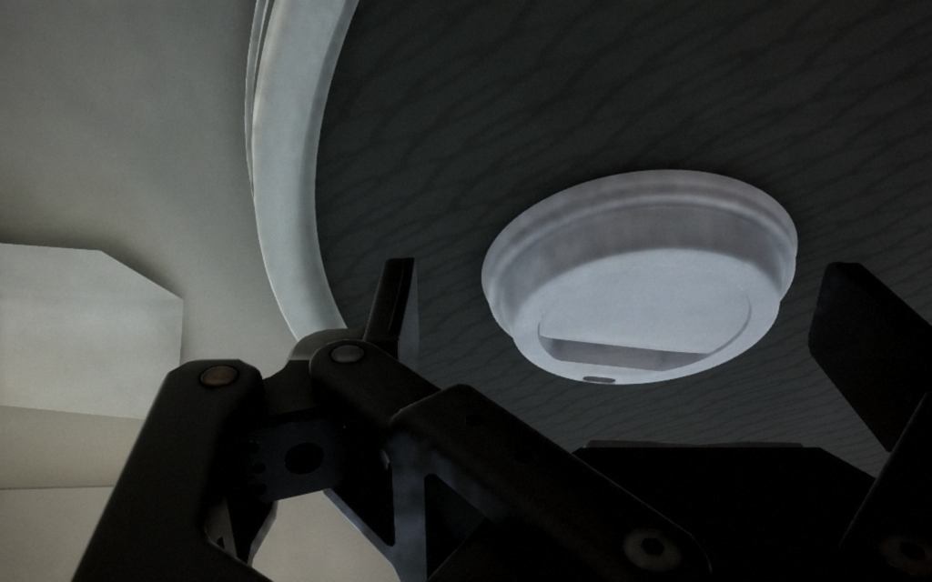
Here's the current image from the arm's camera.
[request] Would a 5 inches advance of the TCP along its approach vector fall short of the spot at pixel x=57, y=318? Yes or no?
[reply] no
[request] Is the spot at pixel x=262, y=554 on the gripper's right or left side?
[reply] left
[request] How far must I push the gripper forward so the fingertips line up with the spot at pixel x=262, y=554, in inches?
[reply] 6.2 inches
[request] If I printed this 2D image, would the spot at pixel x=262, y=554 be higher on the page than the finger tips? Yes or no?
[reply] no
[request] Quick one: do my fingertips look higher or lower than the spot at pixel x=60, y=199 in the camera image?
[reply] lower
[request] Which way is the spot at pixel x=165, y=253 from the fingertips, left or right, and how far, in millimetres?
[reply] 138 millimetres left
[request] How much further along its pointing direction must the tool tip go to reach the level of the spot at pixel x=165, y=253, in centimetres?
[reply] 8.0 centimetres
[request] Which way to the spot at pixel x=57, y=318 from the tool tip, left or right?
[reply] left
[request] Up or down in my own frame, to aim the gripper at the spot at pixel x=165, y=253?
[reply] down
